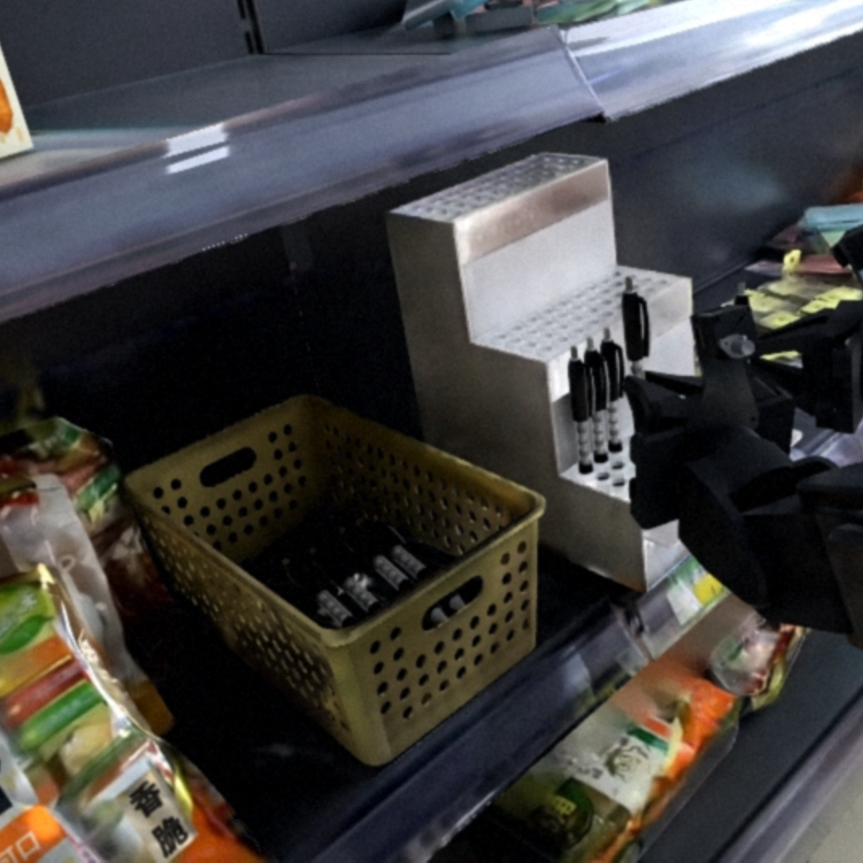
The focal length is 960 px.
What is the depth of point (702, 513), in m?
0.52
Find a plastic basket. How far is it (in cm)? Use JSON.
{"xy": [197, 573], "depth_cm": 66.2}
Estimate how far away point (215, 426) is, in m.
0.79
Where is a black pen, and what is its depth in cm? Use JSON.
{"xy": [633, 300], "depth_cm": 61.3}
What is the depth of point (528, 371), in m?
0.68
